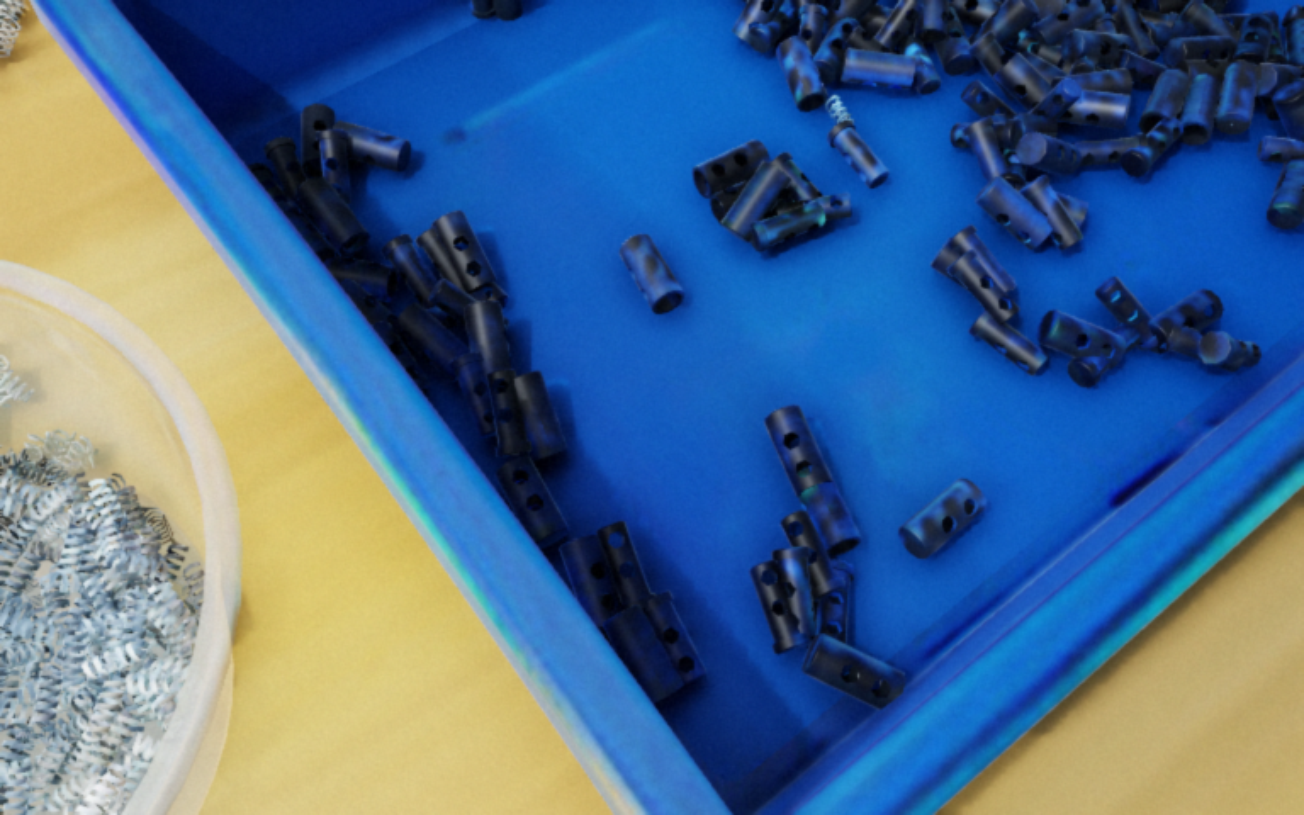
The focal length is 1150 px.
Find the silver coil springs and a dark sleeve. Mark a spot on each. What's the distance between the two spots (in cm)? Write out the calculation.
Silver coil springs: pixel (109, 617), depth ≈ 21.7 cm
Dark sleeve: pixel (953, 520), depth ≈ 23.8 cm
Gap in the image plane ≈ 16.6 cm
Depth gap = 23.8 - 21.7 = 2.1 cm
Total distance = √(gap in the image plane² + depth gap²) = √(16.6² + 2.1²) = 16.7 cm
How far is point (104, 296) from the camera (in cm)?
27.0
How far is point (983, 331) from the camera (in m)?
0.262
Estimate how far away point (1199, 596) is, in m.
0.242
